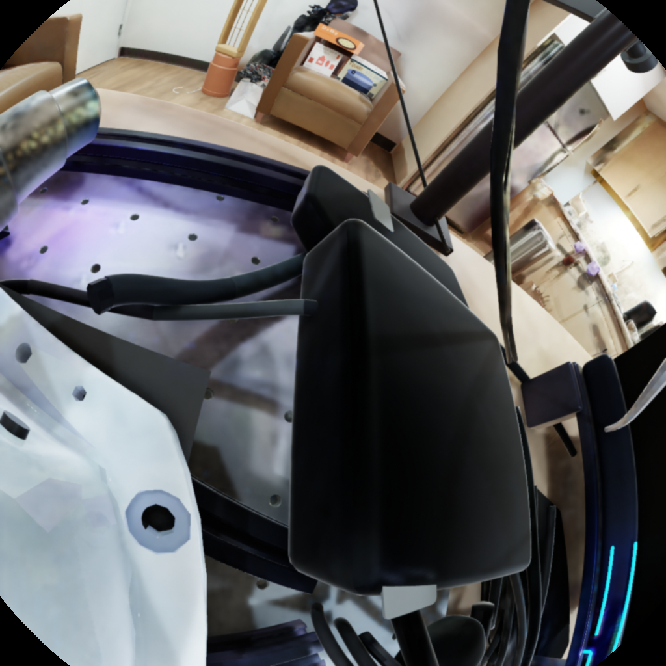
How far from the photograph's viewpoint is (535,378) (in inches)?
9.66

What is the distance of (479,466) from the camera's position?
0.101 m

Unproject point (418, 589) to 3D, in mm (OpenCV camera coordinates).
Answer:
(26, 78, 62)

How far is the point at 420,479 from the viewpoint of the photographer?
0.081 m

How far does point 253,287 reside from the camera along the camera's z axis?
0.135 meters

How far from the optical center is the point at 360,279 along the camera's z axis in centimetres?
10.4

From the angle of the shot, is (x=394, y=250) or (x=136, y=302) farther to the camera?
(x=394, y=250)

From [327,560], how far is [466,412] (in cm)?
7.8

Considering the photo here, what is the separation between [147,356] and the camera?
0.073m

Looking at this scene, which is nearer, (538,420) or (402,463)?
(402,463)

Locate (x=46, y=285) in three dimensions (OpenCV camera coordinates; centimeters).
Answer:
(-11.7, -2.0, 7.8)

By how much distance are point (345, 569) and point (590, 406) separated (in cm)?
27.3

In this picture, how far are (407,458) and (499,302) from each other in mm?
95

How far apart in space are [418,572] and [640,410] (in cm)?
10.4

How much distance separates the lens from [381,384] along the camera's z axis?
0.088m

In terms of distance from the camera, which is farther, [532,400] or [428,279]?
[532,400]

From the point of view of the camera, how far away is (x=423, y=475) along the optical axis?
0.270 ft

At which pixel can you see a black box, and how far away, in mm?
(378, 469), 74 mm
